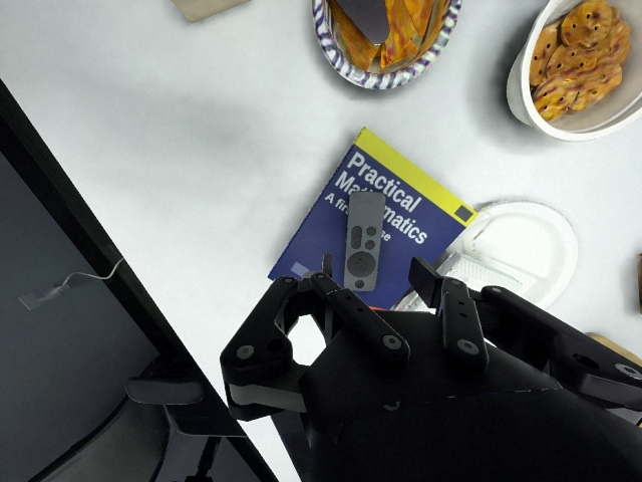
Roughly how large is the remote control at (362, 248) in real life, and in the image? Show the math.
True size ~ 13.8 cm
Edge pixels: (359, 291), (368, 190)
Size in pixels = sqrt((368 - 359)**2 + (291 - 190)**2) = 101 px
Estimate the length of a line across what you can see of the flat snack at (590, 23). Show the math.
True size ~ 4.9 cm
Edge pixels: (563, 19), (610, 26)
Size in pixels = sqrt((610 - 563)**2 + (26 - 19)**2) = 48 px
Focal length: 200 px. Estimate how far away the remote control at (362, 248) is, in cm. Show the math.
Distance from the camera = focal length * true size / size in pixels = 200 * 13.8 / 101 = 27.3 cm
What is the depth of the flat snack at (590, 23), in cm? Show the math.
Distance from the camera = focal length * true size / size in pixels = 200 * 4.9 / 48 = 20.4 cm
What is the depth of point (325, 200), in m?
0.260
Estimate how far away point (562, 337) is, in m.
0.077
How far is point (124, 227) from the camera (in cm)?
33.1
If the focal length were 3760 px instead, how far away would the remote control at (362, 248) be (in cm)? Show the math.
Distance from the camera = focal length * true size / size in pixels = 3760 * 13.8 / 101 = 513.7 cm
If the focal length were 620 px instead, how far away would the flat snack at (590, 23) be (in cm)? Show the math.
Distance from the camera = focal length * true size / size in pixels = 620 * 4.9 / 48 = 63.3 cm
